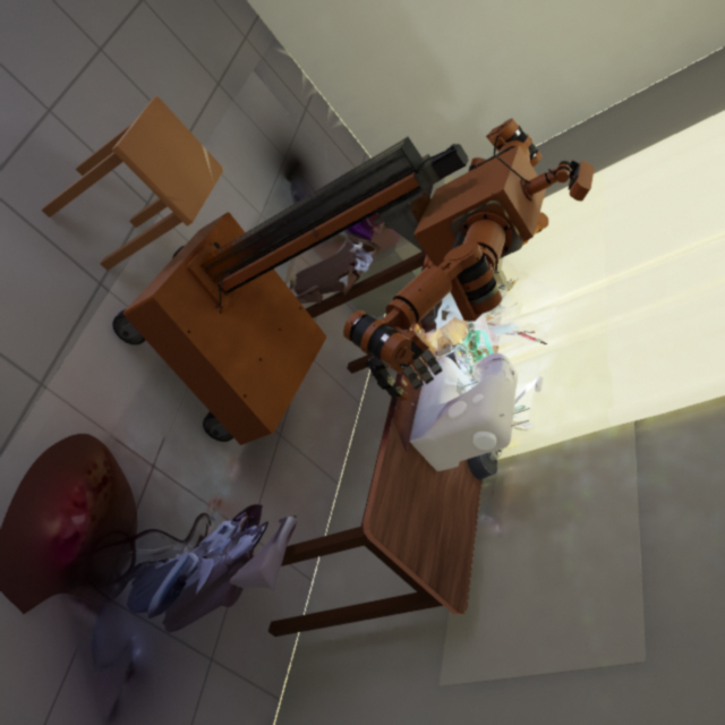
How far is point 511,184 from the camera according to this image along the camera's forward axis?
7.025 ft

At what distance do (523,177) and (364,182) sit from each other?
455mm

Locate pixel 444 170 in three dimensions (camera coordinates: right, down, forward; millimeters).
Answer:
(230, -537, 2228)

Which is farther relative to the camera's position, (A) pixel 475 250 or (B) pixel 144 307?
(B) pixel 144 307

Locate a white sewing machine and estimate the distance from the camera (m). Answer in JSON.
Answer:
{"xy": [451, 420], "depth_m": 2.394}

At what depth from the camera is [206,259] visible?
268.7 centimetres

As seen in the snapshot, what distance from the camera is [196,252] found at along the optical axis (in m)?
2.71

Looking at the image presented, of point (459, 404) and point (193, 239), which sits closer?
point (459, 404)

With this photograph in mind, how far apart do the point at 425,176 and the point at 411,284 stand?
529 mm

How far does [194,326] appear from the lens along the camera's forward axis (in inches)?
101.78

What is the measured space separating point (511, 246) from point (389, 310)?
0.48 m

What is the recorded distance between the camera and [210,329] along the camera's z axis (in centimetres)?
264.0

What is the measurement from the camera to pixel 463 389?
8.708 ft

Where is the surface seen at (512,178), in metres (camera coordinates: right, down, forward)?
(0.408, -0.500, 2.163)

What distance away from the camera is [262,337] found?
9.301 feet

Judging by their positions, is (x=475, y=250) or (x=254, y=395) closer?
(x=475, y=250)

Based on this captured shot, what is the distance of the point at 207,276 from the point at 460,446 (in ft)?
3.35

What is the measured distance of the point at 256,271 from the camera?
2585mm
